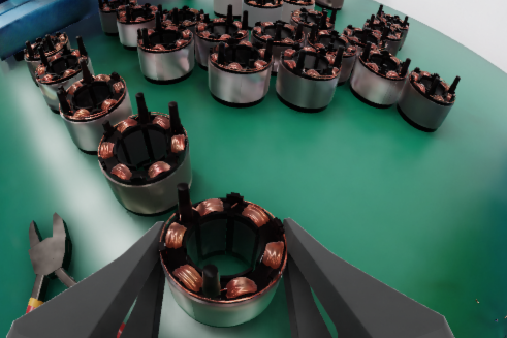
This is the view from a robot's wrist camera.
**Question:** So how far away from us is the copper wound stator near x=267, y=251 in this picture? In centimeters, please. Reply in plain English.
**Answer:** The camera is separated from the copper wound stator near x=267, y=251 by 10cm.

**Question:** What depth does the camera see the stator near x=248, y=83 at? In centimeters, please. Reply in plain English.
**Answer:** The depth of the stator near x=248, y=83 is 20cm.

**Question:** How wide do my fingers need to spread to hold the stator near x=248, y=83? In centimeters, please. Reply in plain English.
**Answer:** To grasp the stator near x=248, y=83, the gripper must open about 5cm.

